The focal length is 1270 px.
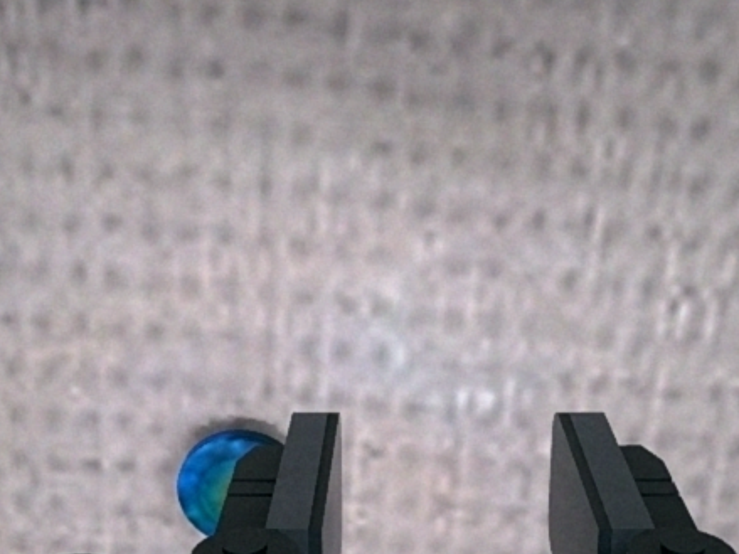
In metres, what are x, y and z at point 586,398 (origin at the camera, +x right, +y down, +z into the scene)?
(0.047, 0.026, 0.273)

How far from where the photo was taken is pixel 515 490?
282 millimetres

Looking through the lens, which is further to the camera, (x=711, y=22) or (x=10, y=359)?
(x=10, y=359)

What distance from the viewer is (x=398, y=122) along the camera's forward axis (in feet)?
0.828

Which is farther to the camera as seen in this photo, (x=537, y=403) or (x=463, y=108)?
(x=537, y=403)

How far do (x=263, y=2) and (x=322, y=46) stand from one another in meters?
0.014

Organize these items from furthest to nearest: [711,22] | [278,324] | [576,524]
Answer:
[278,324], [711,22], [576,524]

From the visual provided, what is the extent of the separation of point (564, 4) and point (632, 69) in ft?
0.060

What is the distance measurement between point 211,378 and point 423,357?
0.151 ft

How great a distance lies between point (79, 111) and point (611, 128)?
10.5 cm

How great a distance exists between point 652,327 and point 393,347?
0.180 feet

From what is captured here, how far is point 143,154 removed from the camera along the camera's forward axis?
0.257 meters

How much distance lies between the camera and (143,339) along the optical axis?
0.272 meters

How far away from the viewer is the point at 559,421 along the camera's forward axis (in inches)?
6.90

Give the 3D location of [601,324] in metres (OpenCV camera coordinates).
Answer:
(0.049, 0.010, 0.266)

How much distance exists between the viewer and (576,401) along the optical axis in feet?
0.896

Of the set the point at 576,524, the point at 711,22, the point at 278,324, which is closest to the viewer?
the point at 576,524

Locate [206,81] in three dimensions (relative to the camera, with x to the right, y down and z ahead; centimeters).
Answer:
(-3.2, -3.8, 25.1)

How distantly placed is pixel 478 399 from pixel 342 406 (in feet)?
0.097

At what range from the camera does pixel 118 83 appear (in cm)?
25.2

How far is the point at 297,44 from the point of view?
0.248m

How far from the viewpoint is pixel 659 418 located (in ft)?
0.898

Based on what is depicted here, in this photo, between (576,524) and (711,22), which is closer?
(576,524)
